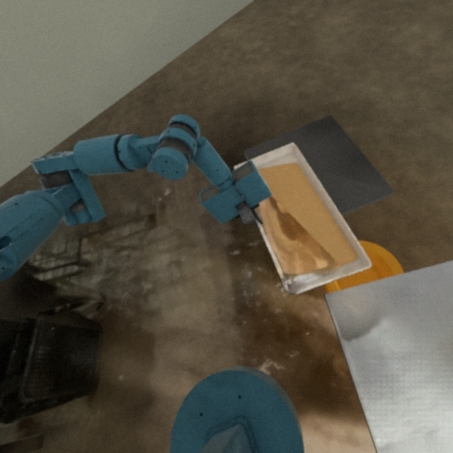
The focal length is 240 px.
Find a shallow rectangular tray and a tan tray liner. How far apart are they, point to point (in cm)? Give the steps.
Shallow rectangular tray: pixel (291, 287), depth ≈ 56.2 cm
Tan tray liner: pixel (304, 236), depth ≈ 60.4 cm
Gap across the image ≈ 12.5 cm
Depth gap = 60.4 - 56.2 = 4.2 cm
Distance = sqrt(gap across the image^2 + depth gap^2) = sqrt(12.5^2 + 4.2^2) = 13.2 cm
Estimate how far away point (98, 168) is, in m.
0.443
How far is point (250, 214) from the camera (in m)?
0.548
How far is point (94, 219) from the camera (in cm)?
54.2
